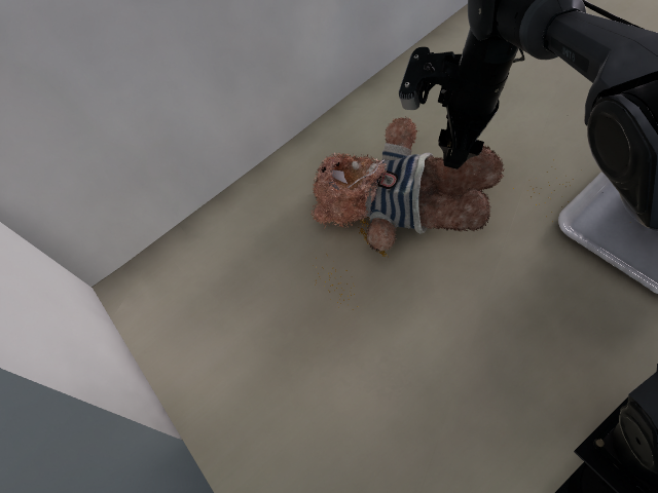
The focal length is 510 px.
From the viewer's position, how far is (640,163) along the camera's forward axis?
309 millimetres

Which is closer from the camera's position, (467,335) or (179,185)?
(467,335)

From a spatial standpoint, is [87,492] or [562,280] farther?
[562,280]

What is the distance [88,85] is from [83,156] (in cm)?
10.8

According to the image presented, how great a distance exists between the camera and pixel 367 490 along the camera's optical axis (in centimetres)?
63.8

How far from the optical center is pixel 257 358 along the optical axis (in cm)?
75.9

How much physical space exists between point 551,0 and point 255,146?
597mm

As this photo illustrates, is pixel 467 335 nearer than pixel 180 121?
Yes

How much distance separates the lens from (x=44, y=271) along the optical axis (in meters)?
0.728

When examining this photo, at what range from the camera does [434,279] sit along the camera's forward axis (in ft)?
2.507

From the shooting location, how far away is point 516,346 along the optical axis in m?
0.689

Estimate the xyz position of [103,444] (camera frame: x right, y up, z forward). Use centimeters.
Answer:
(-26.8, -23.5, 60.2)

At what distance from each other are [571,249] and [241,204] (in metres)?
0.549

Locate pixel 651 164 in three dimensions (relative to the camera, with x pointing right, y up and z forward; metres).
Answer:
(0.193, 0.049, 0.304)

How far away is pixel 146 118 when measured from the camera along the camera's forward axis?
75.2 centimetres

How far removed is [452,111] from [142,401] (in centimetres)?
56.3

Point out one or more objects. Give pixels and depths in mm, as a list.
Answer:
- teddy bear (400, 192): 756 mm

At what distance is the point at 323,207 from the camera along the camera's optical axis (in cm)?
81.3
